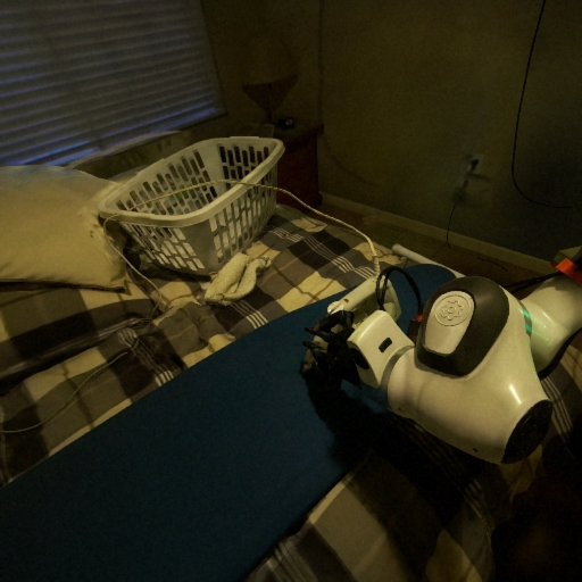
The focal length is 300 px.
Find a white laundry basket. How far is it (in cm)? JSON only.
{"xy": [198, 242], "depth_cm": 83.8}
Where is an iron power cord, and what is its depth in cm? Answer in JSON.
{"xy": [376, 273], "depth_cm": 61.1}
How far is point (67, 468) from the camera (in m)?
0.519
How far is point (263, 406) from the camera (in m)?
0.565
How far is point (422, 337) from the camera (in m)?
0.328
